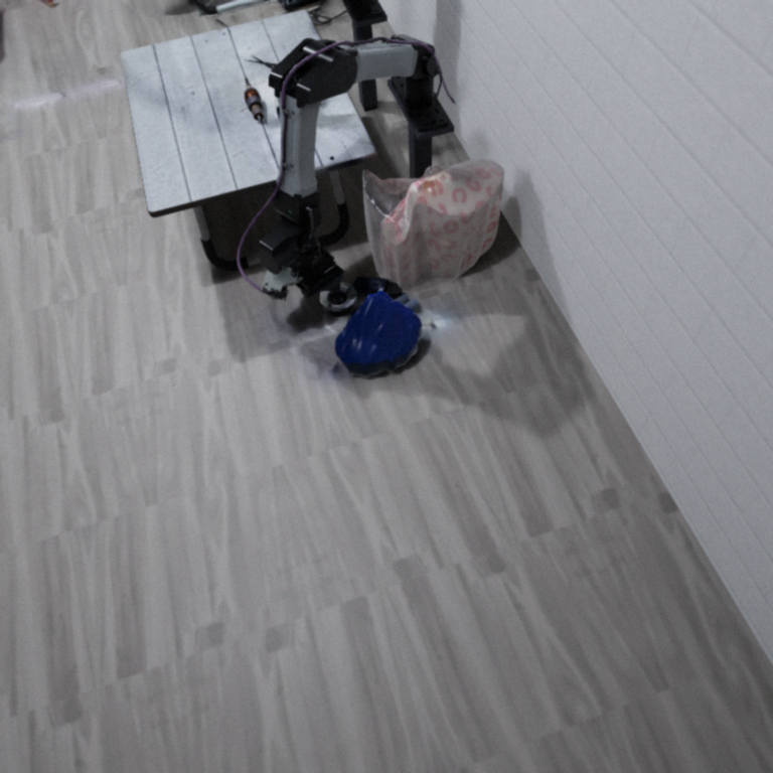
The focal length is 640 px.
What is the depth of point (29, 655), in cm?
112.4
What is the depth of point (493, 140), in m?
1.54
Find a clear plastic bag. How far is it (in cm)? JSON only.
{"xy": [435, 236], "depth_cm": 133.6}
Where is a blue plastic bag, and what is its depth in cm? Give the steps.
Pixel: (372, 345)
Opposite edges: (355, 374), (403, 305)
Span in the image = √((403 - 355)² + (374 - 305)²) = 84 px
True span ≈ 17.9 cm
Depth = focal length × true span / span in the image = 640 × 17.9 / 84 = 136.4 cm
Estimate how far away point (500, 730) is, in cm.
102.2
